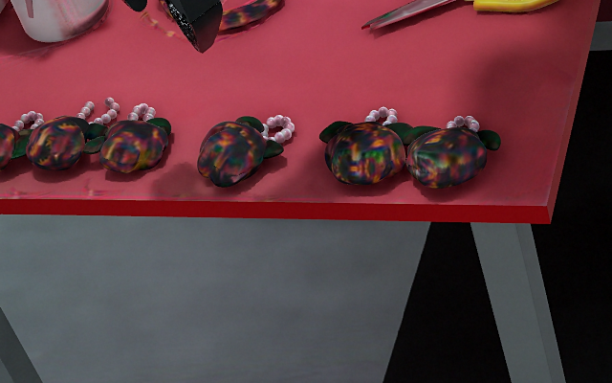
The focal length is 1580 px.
(1) Quick check: width of the multicolour oval ornament seen at 362,156 in meters?
Solution: 0.06m
